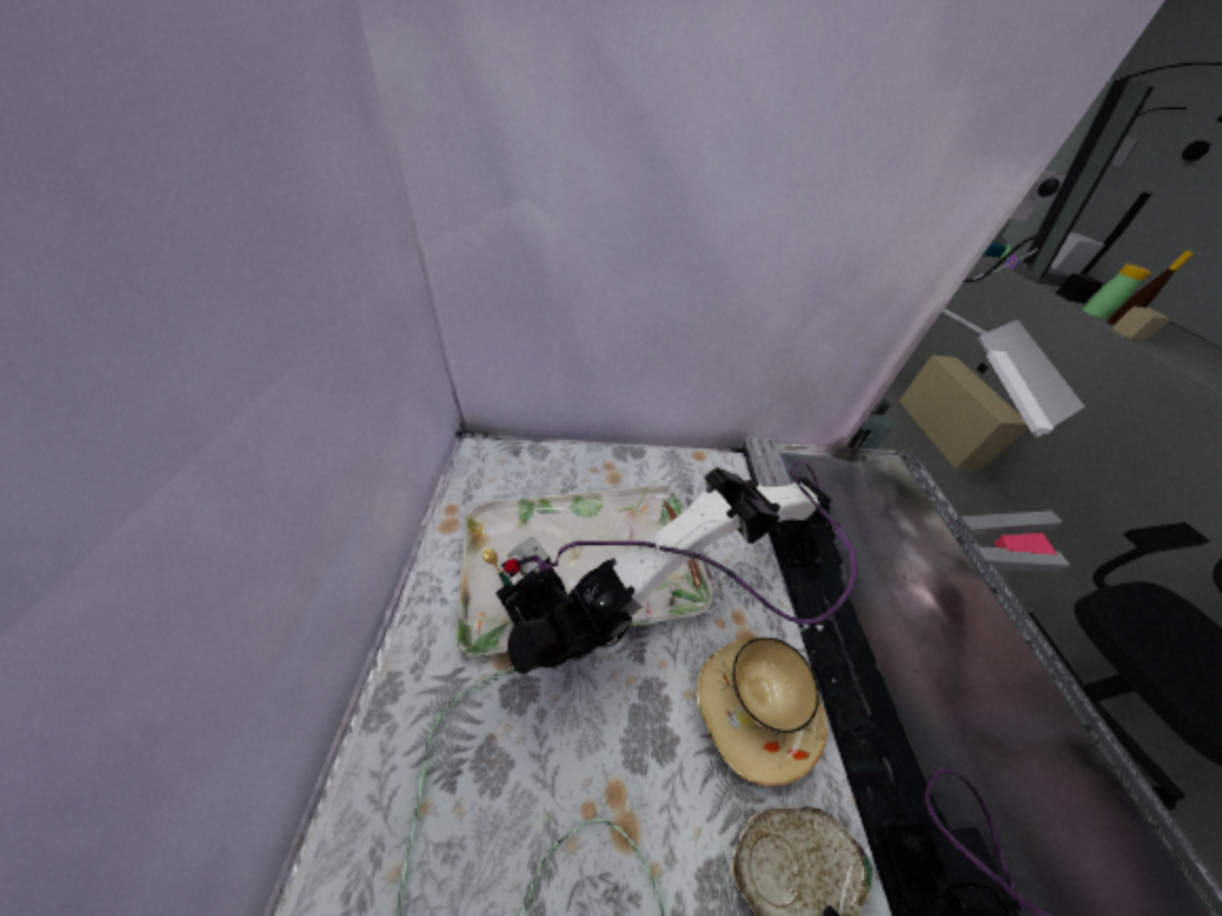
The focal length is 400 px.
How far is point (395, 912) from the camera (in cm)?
44.8
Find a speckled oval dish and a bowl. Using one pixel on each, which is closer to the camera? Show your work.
Speckled oval dish: pixel (807, 868), depth ≈ 51.9 cm
Bowl: pixel (776, 693), depth ≈ 64.3 cm
Depths: 51.9 < 64.3
Closer: speckled oval dish
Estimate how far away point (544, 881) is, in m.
0.48
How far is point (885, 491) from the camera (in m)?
1.06
